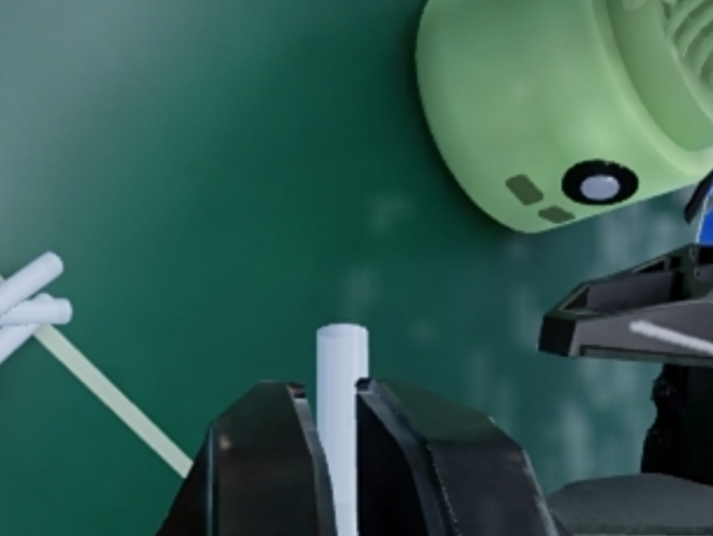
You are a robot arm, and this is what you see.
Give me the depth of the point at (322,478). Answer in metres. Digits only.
0.076

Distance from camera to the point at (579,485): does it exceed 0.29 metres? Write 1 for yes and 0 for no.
0

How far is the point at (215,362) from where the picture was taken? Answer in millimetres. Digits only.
251

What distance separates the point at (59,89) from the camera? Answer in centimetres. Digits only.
23.7

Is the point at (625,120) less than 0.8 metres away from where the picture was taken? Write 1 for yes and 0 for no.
1

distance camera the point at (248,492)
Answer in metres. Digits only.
0.071

